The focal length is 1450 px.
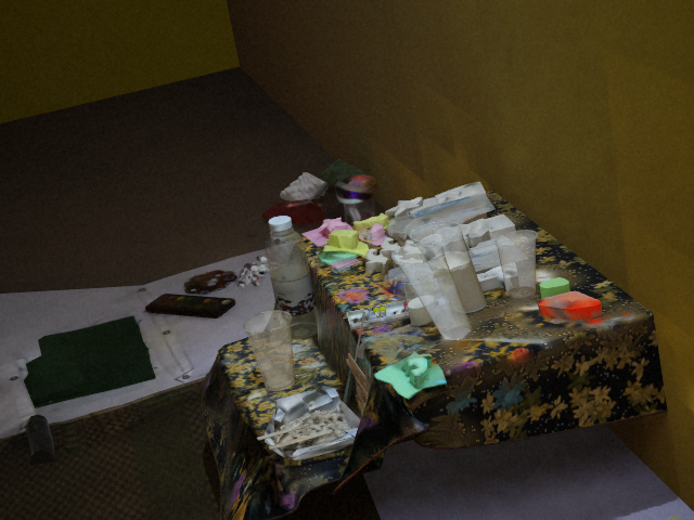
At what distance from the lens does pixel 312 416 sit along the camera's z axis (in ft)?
7.346

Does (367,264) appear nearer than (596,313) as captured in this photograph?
No

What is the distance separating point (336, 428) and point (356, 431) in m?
0.041

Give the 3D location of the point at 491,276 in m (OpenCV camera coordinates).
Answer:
(0.232, 0.027, 2.315)

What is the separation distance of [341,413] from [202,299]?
3.475 ft

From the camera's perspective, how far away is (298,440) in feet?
7.108

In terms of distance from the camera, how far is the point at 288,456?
214.8 cm

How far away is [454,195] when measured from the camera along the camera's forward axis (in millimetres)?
2673

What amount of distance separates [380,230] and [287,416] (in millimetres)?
468

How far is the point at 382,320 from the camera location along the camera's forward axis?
227.1 cm

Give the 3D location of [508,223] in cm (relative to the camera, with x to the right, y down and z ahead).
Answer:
(27.9, -6.3, 250.9)

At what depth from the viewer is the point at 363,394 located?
2214 millimetres

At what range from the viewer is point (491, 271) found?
2.329 metres

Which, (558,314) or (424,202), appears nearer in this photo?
(558,314)

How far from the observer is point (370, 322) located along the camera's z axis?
227.0 cm

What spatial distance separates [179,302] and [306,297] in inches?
31.38

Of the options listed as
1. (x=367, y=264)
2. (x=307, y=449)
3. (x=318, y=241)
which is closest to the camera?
(x=307, y=449)
